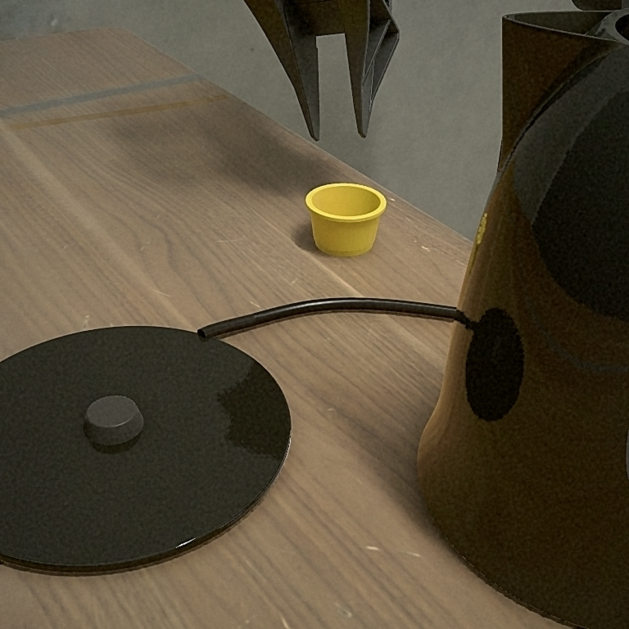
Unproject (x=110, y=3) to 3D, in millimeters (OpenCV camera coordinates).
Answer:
(-243, -371, 1030)

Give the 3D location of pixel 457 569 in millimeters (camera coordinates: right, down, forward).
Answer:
(60, 108, 364)

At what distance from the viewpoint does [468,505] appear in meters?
0.362

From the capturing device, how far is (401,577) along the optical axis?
14.18 inches

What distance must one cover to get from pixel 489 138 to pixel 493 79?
0.355 feet

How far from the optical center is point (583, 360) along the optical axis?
11.60 inches

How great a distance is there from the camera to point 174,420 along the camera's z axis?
16.95 inches

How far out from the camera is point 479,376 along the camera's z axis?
338 millimetres

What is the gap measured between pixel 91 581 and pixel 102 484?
0.050 meters

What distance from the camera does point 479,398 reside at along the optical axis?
1.117 ft

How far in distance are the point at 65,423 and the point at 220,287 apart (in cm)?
15.4

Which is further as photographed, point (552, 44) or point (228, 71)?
point (228, 71)

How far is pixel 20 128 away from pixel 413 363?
1.515 feet

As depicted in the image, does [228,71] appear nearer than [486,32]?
Yes

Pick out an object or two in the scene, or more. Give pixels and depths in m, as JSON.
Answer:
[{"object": "yellow cup", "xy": [331, 207], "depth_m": 0.607}, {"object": "kettle power cable", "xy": [230, 327], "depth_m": 0.499}]

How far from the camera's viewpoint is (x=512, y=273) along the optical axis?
31.2cm

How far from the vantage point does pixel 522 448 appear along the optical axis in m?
0.326

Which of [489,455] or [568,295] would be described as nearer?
[568,295]
